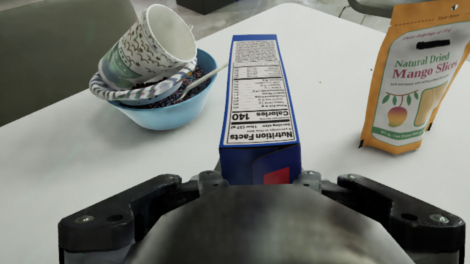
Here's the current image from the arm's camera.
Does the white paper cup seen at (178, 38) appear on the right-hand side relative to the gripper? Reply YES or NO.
NO
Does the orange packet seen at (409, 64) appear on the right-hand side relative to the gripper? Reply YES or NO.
YES
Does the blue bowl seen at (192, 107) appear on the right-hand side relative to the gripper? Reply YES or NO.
NO
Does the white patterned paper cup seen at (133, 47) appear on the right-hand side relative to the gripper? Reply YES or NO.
NO
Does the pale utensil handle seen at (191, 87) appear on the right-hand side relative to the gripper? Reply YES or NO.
NO
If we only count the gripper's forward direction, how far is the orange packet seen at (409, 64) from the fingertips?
147 millimeters
